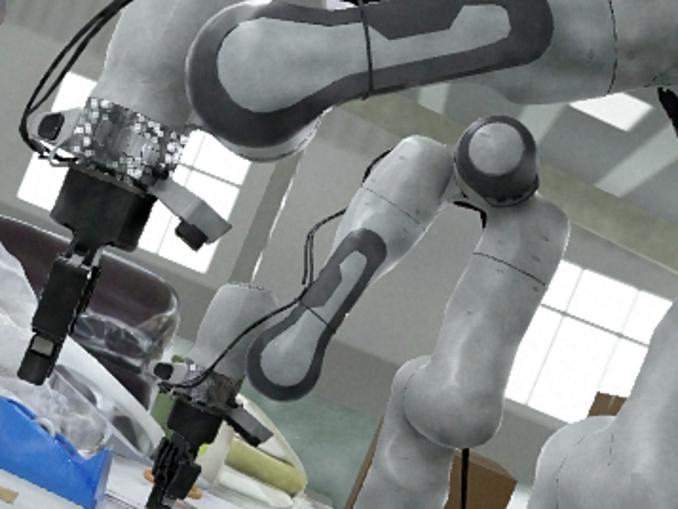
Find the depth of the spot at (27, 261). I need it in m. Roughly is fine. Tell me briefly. Depth: 2.2 metres.
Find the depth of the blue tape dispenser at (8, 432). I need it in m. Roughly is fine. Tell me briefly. Depth: 1.5 metres.
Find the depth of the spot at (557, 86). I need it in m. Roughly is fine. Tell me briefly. Depth: 0.8 metres.
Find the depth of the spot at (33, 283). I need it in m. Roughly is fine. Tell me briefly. Depth: 2.1 metres.
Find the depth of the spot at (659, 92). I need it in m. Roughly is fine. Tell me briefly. Depth: 0.9 metres.
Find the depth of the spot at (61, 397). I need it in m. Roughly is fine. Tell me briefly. Depth: 1.8 metres.
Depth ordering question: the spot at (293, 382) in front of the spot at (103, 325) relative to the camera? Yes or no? Yes
